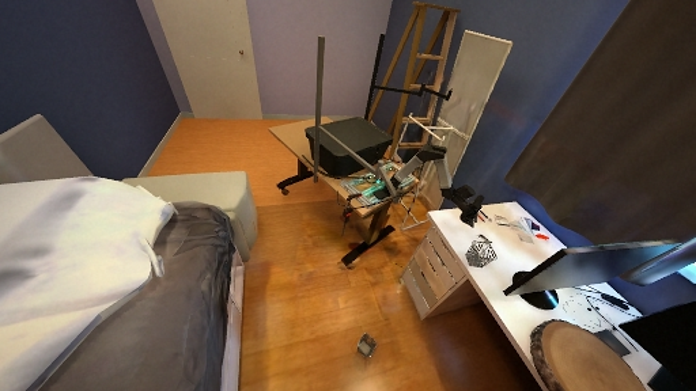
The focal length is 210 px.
<question>depth of the black monitor located at column 572, row 268
(1) 793 mm
(2) 368 mm
(3) 1708 mm</question>
<answer>1</answer>
<question>I want to know how far the desk drawer located at column 450, row 261 is from the camera.
(1) 1231 mm
(2) 1743 mm</question>
<answer>1</answer>
<question>Is the spot at pixel column 154, row 380 nearer to the camera than the white rectangular panel located at column 456, row 124, or the other way round?
(1) the spot at pixel column 154, row 380
(2) the white rectangular panel located at column 456, row 124</question>
<answer>1</answer>
<question>If you stretched a string from the black monitor located at column 572, row 268 straight to the white rectangular panel located at column 456, row 124, how long would it be?
(1) 4350 mm
(2) 2369 mm
(3) 1290 mm
(4) 7987 mm</question>
<answer>3</answer>
<question>Check whether the spot at pixel column 442, row 151 lies at a greater depth than the spot at pixel column 445, row 384.
(1) No
(2) Yes</question>
<answer>1</answer>
<question>how about the spot at pixel column 613, row 0, is it farther than 3000 mm from the camera
(1) No
(2) Yes</question>
<answer>1</answer>
